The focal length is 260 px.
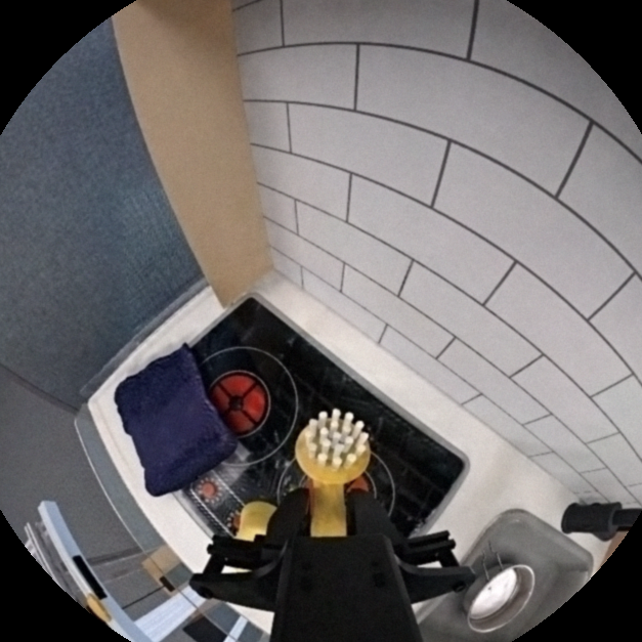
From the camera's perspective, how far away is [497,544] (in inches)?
6.53

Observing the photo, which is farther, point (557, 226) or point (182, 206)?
point (182, 206)

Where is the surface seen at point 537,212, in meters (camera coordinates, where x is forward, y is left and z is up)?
(0.072, -0.088, 0.045)

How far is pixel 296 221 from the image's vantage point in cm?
19.7

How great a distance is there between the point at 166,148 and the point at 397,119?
5.42 inches

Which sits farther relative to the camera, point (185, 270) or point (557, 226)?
point (185, 270)

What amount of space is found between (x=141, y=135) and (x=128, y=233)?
138 mm

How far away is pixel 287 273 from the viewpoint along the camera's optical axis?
27.5 cm

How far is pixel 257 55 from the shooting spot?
9.3 centimetres

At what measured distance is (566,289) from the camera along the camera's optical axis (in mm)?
78

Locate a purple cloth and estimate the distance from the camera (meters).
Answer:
(164,400), 0.187 meters

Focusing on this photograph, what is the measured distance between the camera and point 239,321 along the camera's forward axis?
24.6 centimetres

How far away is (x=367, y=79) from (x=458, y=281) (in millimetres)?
115

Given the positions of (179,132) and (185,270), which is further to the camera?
(185,270)

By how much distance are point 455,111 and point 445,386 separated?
20.4 cm

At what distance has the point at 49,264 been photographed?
0.625ft

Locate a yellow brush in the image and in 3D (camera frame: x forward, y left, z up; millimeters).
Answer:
[325, 437], at (124, -2, -61)

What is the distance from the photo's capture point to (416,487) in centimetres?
16.4

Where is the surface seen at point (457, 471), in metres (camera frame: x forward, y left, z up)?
(0.168, -0.114, -0.126)
